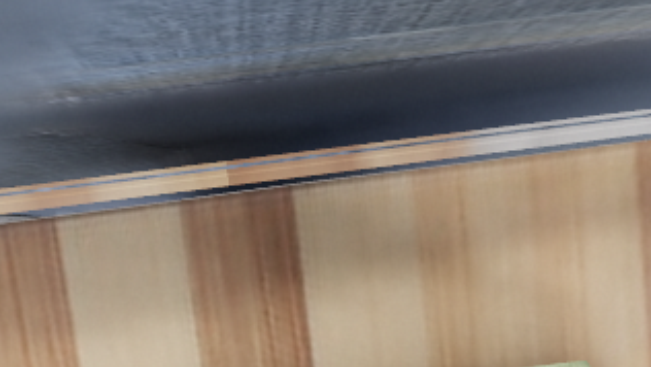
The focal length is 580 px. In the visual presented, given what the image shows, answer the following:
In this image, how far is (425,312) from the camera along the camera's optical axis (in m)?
0.153

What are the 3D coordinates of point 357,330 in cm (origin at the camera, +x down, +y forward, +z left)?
(3.9, 15.0, -0.8)

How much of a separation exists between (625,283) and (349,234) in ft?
0.250

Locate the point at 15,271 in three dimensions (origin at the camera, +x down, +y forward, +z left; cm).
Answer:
(2.2, 13.7, 7.9)

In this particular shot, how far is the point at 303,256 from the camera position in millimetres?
149

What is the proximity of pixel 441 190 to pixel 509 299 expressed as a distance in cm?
3.5

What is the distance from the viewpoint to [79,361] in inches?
5.43

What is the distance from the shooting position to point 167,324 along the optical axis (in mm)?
142

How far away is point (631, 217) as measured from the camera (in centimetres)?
16.4

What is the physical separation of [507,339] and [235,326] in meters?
0.073

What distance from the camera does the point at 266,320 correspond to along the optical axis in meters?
0.146

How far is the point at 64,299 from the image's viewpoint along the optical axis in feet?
0.455

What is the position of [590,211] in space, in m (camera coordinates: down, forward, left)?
(0.009, 0.163, -0.069)

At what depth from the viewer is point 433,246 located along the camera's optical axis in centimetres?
15.5

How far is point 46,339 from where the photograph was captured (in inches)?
5.40
